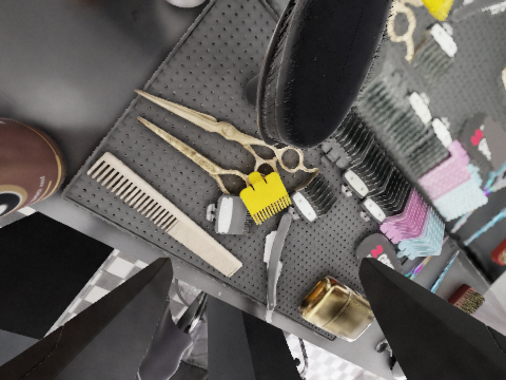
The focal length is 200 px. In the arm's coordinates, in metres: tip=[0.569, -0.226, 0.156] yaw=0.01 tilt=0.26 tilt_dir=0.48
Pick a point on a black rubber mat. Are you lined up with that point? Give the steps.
Black rubber mat: at (205, 188)
Spot straight below the gripper: (228, 187)
Gap right in the picture ≈ -0.026 m
Gap up in the picture ≈ 0.000 m
Picture right, in the arm's axes = (cos(yaw), sin(yaw)) = (cos(0.01), sin(0.01)) = (1.000, 0.010)
Picture up, in the arm's axes = (-sin(yaw), cos(yaw)) = (-0.010, 1.000)
Move = gap right × picture right + gap up × picture up = -0.026 × (1.000, 0.010) + 0.000 × (-0.010, 1.000) = (-0.026, 0.000) m
New position = tip + move = (0.569, -0.226) + (-0.026, 0.000) = (0.543, -0.226) m
Distance to move = √((-0.026)² + 0.000²) = 0.026 m
Lined up (within 0.02 m)? 0.026 ≥ 0.02, so no
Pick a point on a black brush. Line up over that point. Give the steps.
Black brush: at (298, 77)
Spot straight below the gripper: (228, 187)
Gap right in the picture ≈ 0.015 m
Gap up in the picture ≈ 0.076 m
Picture right, in the arm's axes = (cos(yaw), sin(yaw)) = (cos(0.01), sin(0.01)) = (1.000, 0.010)
Picture up, in the arm's axes = (-sin(yaw), cos(yaw)) = (-0.010, 1.000)
Move = gap right × picture right + gap up × picture up = 0.015 × (1.000, 0.010) + 0.076 × (-0.010, 1.000) = (0.014, 0.076) m
New position = tip + move = (0.569, -0.226) + (0.014, 0.076) = (0.583, -0.150) m
Distance to move = √(0.014² + 0.076²) = 0.077 m
Already lined up (within 0.02 m)? 0.077 ≥ 0.02, so no
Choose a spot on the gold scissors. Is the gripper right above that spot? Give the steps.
Gold scissors: at (169, 138)
Spot straight below the gripper: (228, 187)
Gap right in the picture ≈ -0.054 m
Gap up in the picture ≈ 0.052 m
Picture right, in the arm's axes = (cos(yaw), sin(yaw)) = (cos(0.01), sin(0.01)) = (1.000, 0.010)
Picture up, in the arm's axes = (-sin(yaw), cos(yaw)) = (-0.010, 1.000)
Move = gap right × picture right + gap up × picture up = -0.054 × (1.000, 0.010) + 0.052 × (-0.010, 1.000) = (-0.055, 0.051) m
New position = tip + move = (0.569, -0.226) + (-0.055, 0.051) = (0.514, -0.175) m
Distance to move = √((-0.055)² + 0.051²) = 0.075 m
Lined up (within 0.02 m)? 0.075 ≥ 0.02, so no
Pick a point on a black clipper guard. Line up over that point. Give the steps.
Black clipper guard: at (376, 209)
Spot straight below the gripper: (228, 187)
Gap right in the picture ≈ 0.191 m
Gap up in the picture ≈ -0.038 m
Picture right, in the arm's axes = (cos(yaw), sin(yaw)) = (cos(0.01), sin(0.01)) = (1.000, 0.010)
Picture up, in the arm's axes = (-sin(yaw), cos(yaw)) = (-0.010, 1.000)
Move = gap right × picture right + gap up × picture up = 0.191 × (1.000, 0.010) + (-0.038) × (-0.010, 1.000) = (0.191, -0.036) m
New position = tip + move = (0.569, -0.226) + (0.191, -0.036) = (0.760, -0.262) m
Distance to move = √(0.191² + (-0.036)²) = 0.194 m
Already lined up (within 0.02 m)? 0.194 ≥ 0.02, so no
